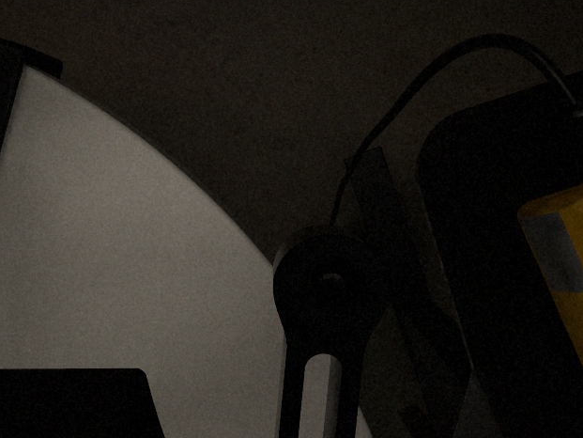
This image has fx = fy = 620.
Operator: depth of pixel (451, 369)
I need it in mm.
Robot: 722 mm
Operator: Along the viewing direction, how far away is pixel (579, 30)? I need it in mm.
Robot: 1061 mm
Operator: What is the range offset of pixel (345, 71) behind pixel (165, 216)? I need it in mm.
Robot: 686 mm
